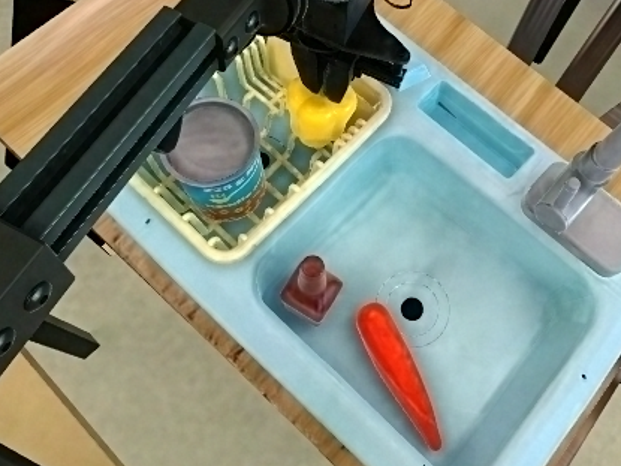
Checking the brown bottle at (317,282) against the yellow dish rack at (273,56), the one with less depth is the brown bottle.
Comparing the spot at pixel (358,24) and the spot at pixel (448,424), the more distant object is the spot at pixel (448,424).
The camera depth at the spot at pixel (506,388) is 446 mm.
